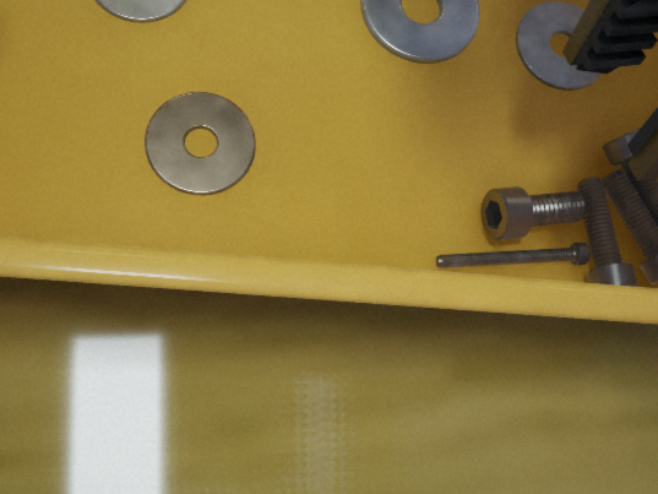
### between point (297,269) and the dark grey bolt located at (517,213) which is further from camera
the dark grey bolt located at (517,213)

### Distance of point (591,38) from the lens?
13 cm

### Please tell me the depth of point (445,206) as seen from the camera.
17 cm

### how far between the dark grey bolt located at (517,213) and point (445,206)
2 cm

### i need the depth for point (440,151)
17 cm

